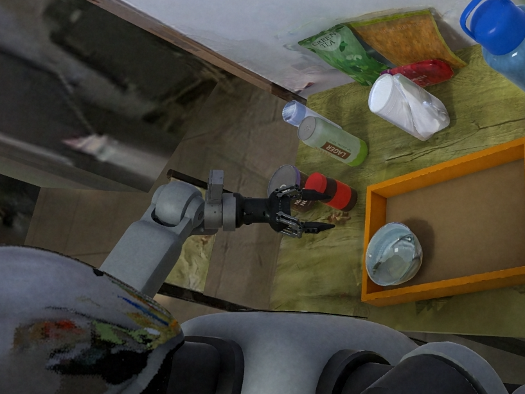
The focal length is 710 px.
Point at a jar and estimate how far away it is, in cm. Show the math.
Pixel: (349, 199)
Opposite edges: (333, 207), (343, 183)
Size in pixels = √((343 - 333)² + (207 - 183)²) = 26 px
True size ≈ 5.6 cm
Depth = focal length · true size / size in pixels = 710 · 5.6 / 26 = 152.9 cm
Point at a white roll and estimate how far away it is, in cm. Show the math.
Pixel: (412, 108)
Opposite edges: (373, 85), (445, 127)
Size in pixels = √((445 - 373)² + (127 - 85)²) = 83 px
True size ≈ 16.5 cm
Depth = focal length · true size / size in pixels = 710 · 16.5 / 83 = 141.1 cm
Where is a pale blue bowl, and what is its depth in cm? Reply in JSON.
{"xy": [398, 243], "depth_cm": 140.0}
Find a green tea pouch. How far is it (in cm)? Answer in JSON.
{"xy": [366, 71], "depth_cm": 156.9}
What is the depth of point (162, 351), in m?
0.622
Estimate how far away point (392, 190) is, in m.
1.451
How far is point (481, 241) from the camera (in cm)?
127.7
